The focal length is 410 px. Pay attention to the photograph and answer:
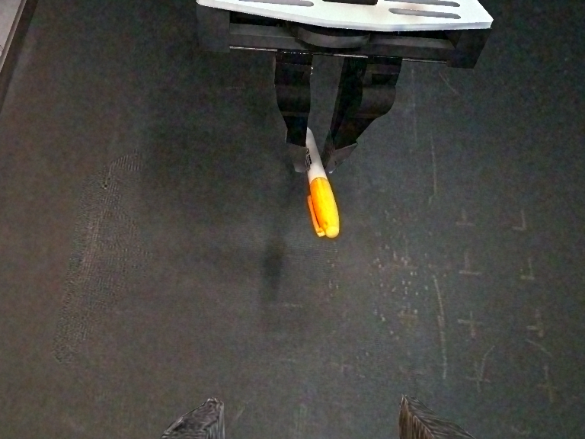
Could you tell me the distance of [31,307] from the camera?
32.1 cm

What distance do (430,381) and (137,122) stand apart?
33.2 centimetres

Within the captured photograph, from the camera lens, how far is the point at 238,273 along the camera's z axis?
0.33 m

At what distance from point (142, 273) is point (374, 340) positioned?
7.56 inches

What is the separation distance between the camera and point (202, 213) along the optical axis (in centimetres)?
34.9

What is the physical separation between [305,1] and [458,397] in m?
0.28

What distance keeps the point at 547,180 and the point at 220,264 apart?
0.29 meters

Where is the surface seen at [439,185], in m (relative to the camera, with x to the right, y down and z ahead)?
(0.130, -0.030, 0.361)

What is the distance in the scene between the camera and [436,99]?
0.39 meters

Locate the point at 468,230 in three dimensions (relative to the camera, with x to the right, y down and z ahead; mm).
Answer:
(149, 9, 347)

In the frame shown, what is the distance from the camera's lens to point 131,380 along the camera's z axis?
0.30m

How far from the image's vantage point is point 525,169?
1.205ft

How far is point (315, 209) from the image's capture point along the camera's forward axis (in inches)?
9.72

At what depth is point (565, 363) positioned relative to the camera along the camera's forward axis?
31.2 cm

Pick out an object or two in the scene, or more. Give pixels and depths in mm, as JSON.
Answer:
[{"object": "orange cylinder", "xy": [325, 198], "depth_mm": 247}]

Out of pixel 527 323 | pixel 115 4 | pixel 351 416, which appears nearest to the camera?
pixel 351 416

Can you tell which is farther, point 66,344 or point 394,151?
point 394,151

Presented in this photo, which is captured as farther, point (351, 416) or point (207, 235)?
point (207, 235)
